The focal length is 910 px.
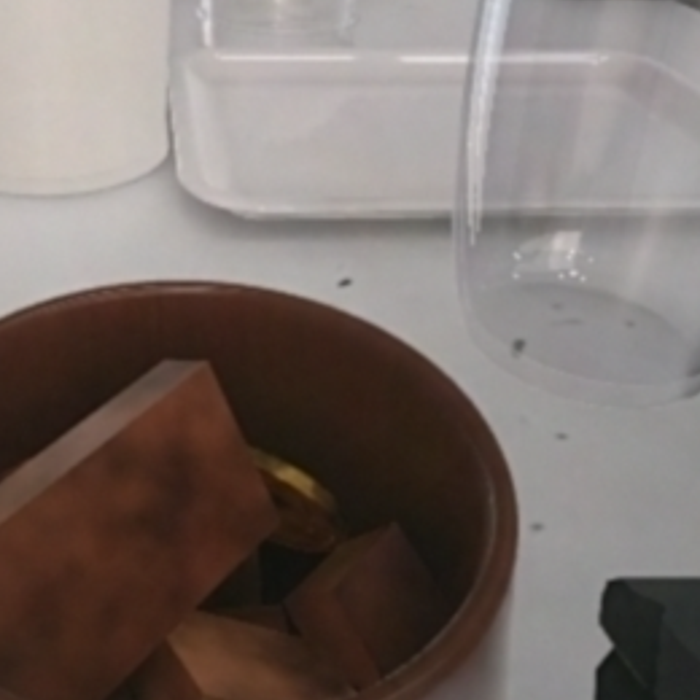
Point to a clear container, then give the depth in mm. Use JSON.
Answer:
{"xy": [636, 30], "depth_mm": 183}

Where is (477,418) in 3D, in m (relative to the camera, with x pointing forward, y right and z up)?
(0.103, 0.013, -0.007)

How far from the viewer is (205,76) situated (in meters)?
0.41

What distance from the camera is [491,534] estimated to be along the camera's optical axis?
0.296 feet

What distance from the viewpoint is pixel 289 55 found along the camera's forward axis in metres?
0.43

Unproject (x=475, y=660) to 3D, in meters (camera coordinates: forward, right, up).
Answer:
(0.081, 0.009, -0.025)

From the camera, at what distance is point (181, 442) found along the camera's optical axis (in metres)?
0.11

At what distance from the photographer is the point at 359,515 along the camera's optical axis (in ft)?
0.44

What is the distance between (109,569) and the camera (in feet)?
0.34

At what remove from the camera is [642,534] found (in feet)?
0.69

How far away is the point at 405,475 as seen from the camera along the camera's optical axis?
12.1 centimetres
